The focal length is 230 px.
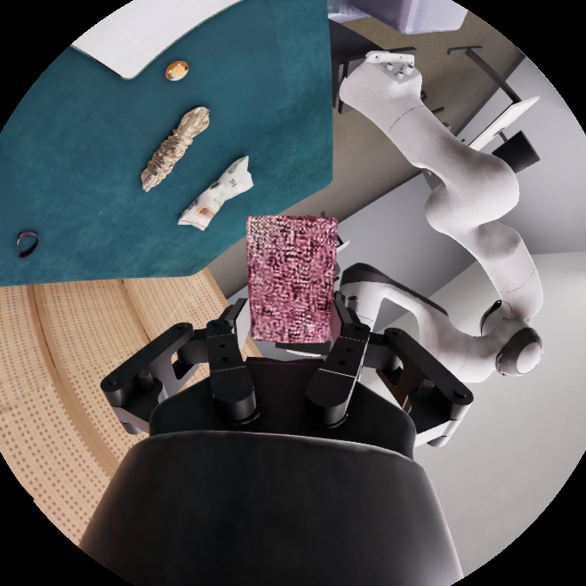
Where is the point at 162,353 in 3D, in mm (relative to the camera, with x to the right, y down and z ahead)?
(-55, 26, 84)

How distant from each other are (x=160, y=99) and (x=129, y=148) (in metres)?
0.087

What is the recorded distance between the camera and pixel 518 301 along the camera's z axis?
11.87 inches

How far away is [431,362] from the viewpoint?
79 millimetres

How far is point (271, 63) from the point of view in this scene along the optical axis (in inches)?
8.71

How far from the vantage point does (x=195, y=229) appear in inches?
23.60

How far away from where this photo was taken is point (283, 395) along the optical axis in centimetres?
6.8

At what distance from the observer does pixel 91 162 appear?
0.646 feet

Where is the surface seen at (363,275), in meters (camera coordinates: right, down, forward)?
(0.139, -0.034, 0.439)

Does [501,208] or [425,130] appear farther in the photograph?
[425,130]

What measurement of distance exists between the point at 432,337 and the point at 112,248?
2.364 feet

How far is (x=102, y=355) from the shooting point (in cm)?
64.3

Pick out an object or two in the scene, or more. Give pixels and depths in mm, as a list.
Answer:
- playing card [306,268]: 144 mm
- white snack bag [235,173]: 434 mm

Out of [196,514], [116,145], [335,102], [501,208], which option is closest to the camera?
[196,514]

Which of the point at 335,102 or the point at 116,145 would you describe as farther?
the point at 335,102

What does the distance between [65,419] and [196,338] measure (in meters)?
0.777

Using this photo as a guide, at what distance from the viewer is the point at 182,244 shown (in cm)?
62.5

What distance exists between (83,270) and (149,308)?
66.2 cm
